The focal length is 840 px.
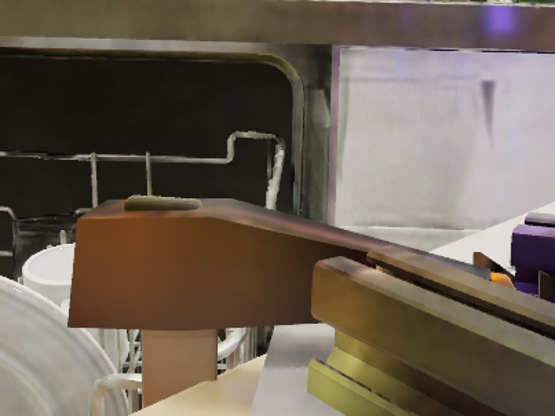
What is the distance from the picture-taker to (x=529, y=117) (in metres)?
0.758

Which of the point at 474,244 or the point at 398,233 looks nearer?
the point at 474,244

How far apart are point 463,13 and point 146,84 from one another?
746mm

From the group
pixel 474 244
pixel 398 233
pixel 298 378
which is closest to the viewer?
pixel 298 378

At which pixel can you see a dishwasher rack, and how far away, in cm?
[37,230], 90.1 cm

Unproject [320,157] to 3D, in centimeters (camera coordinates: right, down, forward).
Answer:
(4.1, -4.8, 80.0)

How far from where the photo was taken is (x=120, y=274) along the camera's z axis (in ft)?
0.630

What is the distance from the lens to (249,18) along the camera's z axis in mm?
742

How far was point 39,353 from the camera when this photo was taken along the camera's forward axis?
0.456 meters

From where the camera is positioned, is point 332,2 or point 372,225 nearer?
point 332,2

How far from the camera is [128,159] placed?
0.871m

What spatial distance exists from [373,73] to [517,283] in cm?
56.7

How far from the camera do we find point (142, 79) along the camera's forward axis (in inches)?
53.91

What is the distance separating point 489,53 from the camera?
0.747m

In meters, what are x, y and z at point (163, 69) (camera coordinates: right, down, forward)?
(-0.185, -0.226, 1.363)

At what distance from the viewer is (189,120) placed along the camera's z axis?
1381 millimetres

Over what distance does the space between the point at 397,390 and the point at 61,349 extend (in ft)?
1.083

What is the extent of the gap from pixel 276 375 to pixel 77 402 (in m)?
0.313
